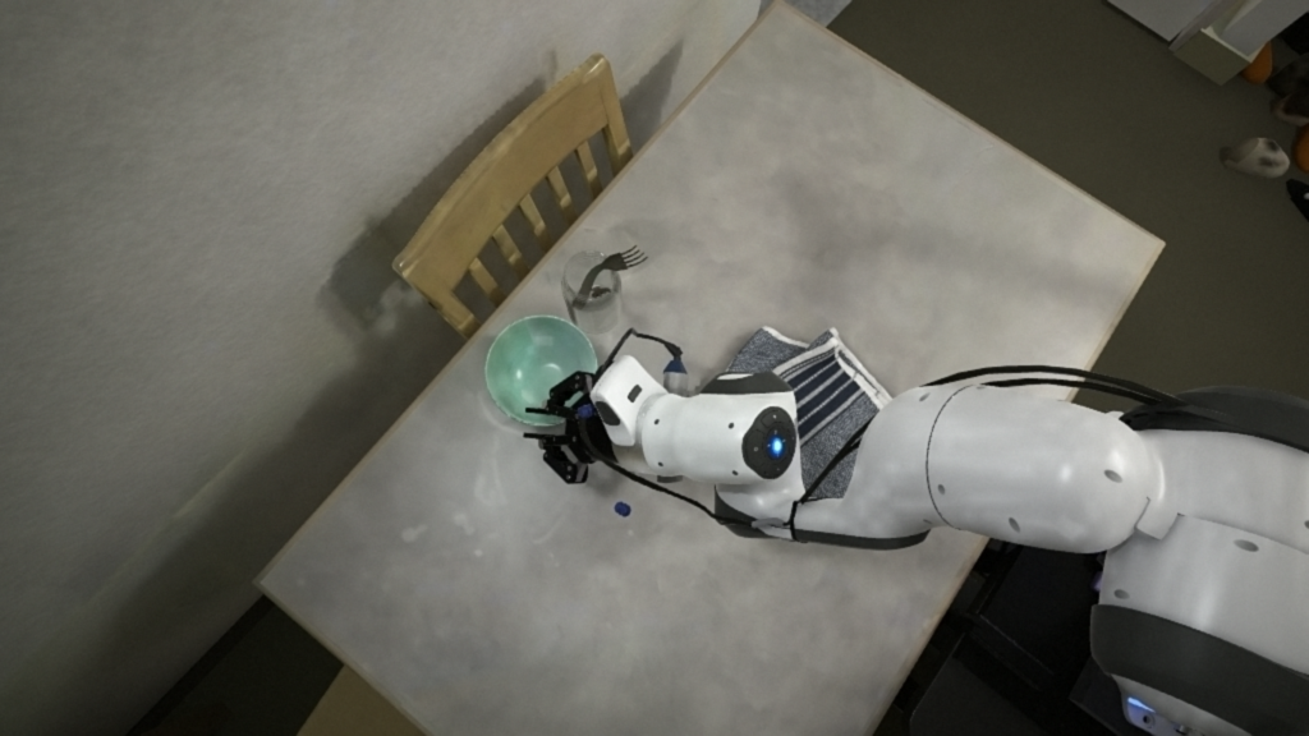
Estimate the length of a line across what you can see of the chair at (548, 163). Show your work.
Actual size ~ 41.4 cm
Edge pixels: (425, 300), (616, 89)
Size in pixels = sqrt((616 - 425)**2 + (300 - 89)**2) = 285 px
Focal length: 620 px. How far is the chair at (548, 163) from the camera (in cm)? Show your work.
Distance from the camera = focal length * actual size / size in pixels = 620 * 41.4 / 285 = 90.1 cm
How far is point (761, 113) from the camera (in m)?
1.004
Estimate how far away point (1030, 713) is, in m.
0.788
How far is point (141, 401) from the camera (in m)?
0.737
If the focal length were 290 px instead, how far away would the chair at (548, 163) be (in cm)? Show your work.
Distance from the camera = focal length * actual size / size in pixels = 290 * 41.4 / 285 = 42.1 cm
